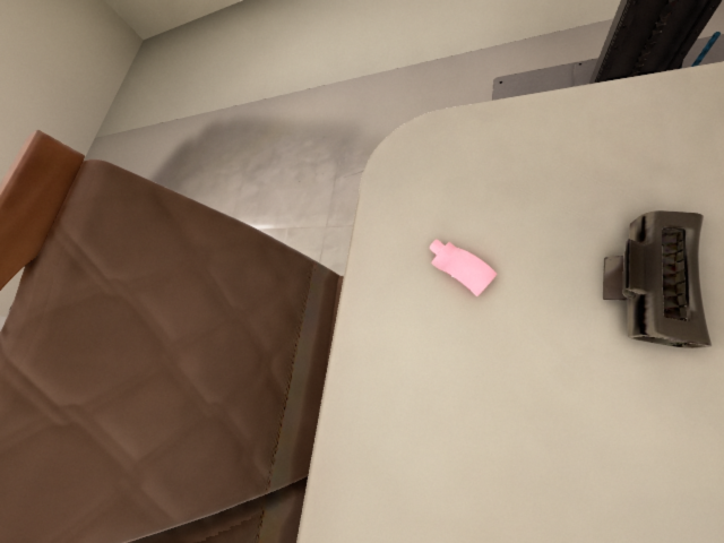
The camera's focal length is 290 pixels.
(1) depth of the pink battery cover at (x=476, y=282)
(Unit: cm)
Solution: Close to 27.6 centimetres.
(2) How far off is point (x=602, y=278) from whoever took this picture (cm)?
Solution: Point (x=602, y=278) sits about 25.3 centimetres away.
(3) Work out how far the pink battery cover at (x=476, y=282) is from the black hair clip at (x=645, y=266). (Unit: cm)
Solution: Just about 11.9 centimetres.
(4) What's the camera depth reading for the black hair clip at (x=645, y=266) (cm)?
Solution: Depth: 22.0 centimetres.
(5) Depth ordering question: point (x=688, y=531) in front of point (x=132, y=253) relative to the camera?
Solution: Yes.
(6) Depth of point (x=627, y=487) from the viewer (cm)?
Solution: The camera is 20.8 centimetres from point (x=627, y=487).
